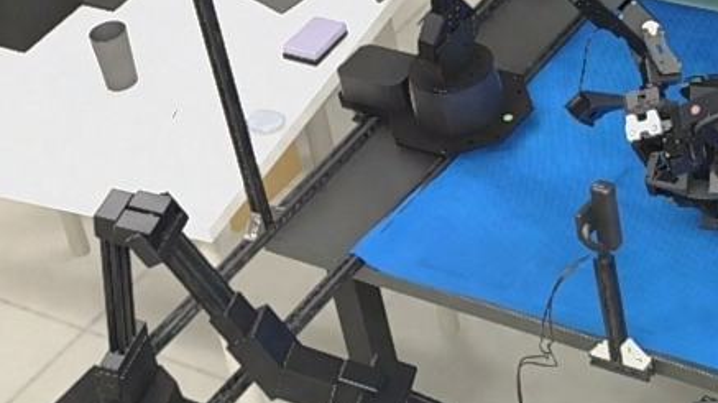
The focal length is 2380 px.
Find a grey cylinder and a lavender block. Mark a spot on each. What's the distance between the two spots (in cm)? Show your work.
Grey cylinder: pixel (107, 53), depth ≈ 367.0 cm
Lavender block: pixel (309, 46), depth ≈ 365.8 cm
Offset across the image ≈ 31.2 cm
Depth offset = 367.0 - 365.8 = 1.2 cm
Distance = √(offset across the image² + depth offset²) = √(31.2² + 1.2²) = 31.2 cm
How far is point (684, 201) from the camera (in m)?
2.956
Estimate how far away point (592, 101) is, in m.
3.112
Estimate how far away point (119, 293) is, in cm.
281.4
